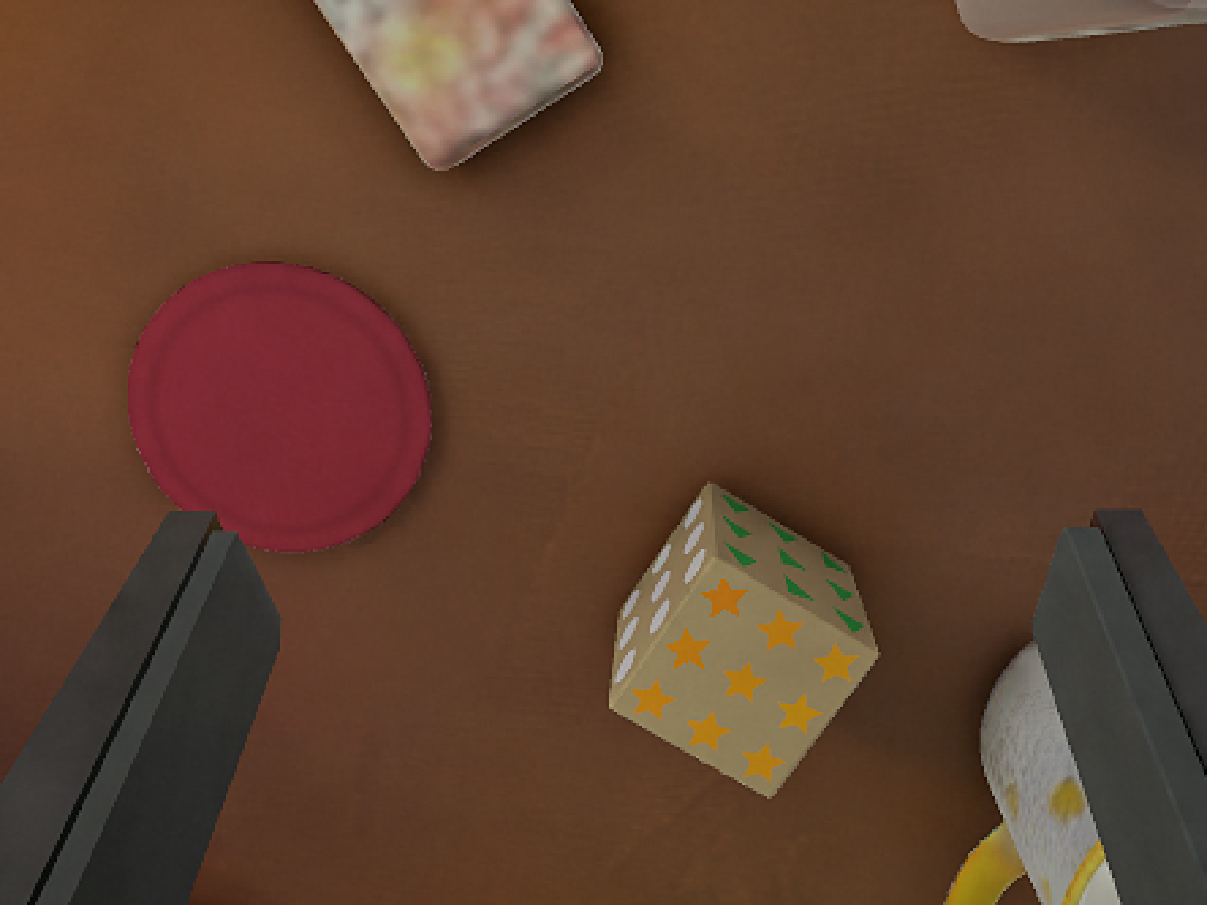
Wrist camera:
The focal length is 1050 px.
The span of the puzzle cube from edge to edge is 6.9 cm.
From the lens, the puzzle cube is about 27.6 cm away.
